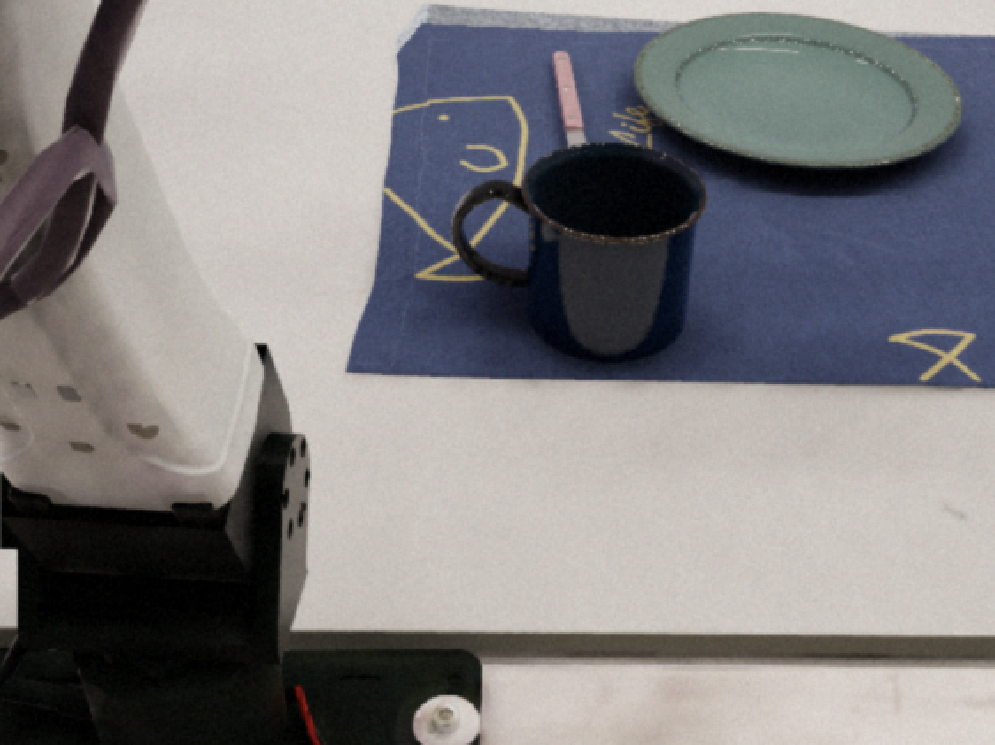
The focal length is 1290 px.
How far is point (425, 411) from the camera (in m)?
0.62
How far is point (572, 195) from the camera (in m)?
0.69
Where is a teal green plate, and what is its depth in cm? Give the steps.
Location: (841, 73)
Opposite edges: (632, 70), (962, 111)
Apparent size = √((962 − 632)² + (111 − 70)²) = 333 px
Physical size ≈ 22.2 cm
Distance from the camera = focal length × physical size / apparent size = 1290 × 22.2 / 333 = 86.0 cm
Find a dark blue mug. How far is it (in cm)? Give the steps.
Location: (586, 275)
Opposite edges: (451, 224), (692, 266)
Apparent size = √((692 − 451)² + (266 − 224)²) = 245 px
Physical size ≈ 12.3 cm
Distance from the camera = focal length × physical size / apparent size = 1290 × 12.3 / 245 = 64.8 cm
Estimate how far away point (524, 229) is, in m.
0.75
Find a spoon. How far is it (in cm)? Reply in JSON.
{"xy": [565, 103], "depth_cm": 85.3}
